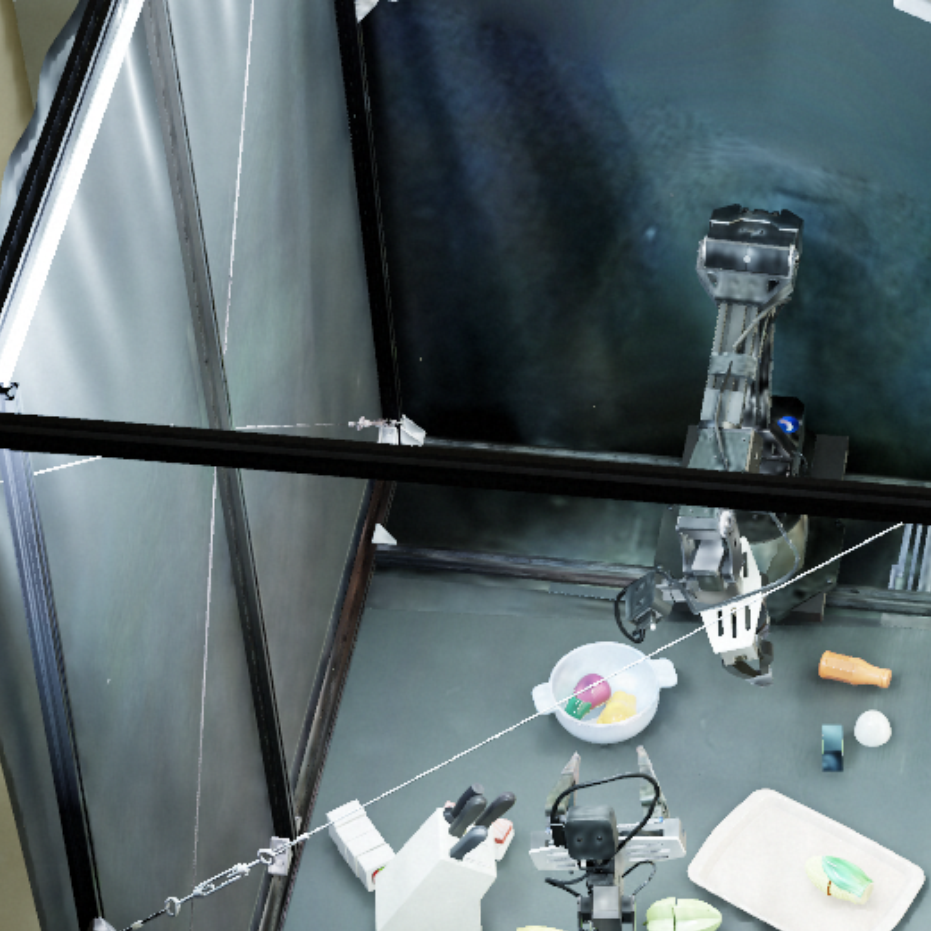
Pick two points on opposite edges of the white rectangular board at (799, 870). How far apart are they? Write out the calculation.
True size ≈ 22.5 cm
Edge pixels: (716, 826), (896, 923)
Size in the image = √((896 - 716)² + (923 - 826)²) = 204 px
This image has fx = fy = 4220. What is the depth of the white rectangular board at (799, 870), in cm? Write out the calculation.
Distance from the camera = focal length × true size / size in the image = 4220 × 22.5 / 204 = 465.4 cm
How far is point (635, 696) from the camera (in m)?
4.587
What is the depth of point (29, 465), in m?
3.240
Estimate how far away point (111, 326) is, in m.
3.641
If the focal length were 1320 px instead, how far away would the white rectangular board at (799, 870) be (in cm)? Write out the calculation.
Distance from the camera = focal length × true size / size in the image = 1320 × 22.5 / 204 = 145.6 cm
